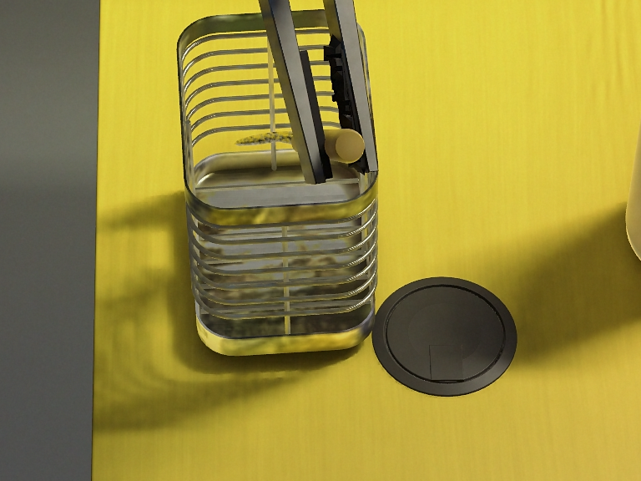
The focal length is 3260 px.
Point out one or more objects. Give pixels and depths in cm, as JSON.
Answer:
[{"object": "black disc", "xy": [413, 330], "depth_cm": 136.8}, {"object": "wooden utensil", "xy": [336, 140], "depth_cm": 116.4}, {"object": "silver wire utensil holder", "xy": [264, 239], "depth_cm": 129.1}]

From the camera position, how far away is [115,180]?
141.5 cm

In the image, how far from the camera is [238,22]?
133.6cm

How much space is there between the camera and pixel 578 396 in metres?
1.35

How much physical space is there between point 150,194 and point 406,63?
0.445 ft

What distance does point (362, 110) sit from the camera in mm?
1182

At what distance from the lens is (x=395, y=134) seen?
1434 millimetres

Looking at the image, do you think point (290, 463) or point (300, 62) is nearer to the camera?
point (300, 62)

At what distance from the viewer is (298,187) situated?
1.41 metres

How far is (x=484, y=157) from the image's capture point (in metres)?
1.43

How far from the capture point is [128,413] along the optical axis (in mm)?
1343

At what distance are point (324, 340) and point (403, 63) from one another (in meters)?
0.17

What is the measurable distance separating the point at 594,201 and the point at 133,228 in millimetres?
200

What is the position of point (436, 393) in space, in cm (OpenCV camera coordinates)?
(4.8, 6.3, 135.0)

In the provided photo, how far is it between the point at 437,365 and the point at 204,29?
17.0 centimetres

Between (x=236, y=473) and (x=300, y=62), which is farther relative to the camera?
(x=236, y=473)

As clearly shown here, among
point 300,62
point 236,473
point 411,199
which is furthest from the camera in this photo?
point 411,199

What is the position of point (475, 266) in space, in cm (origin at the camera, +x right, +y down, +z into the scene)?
(6.6, 1.1, 139.2)
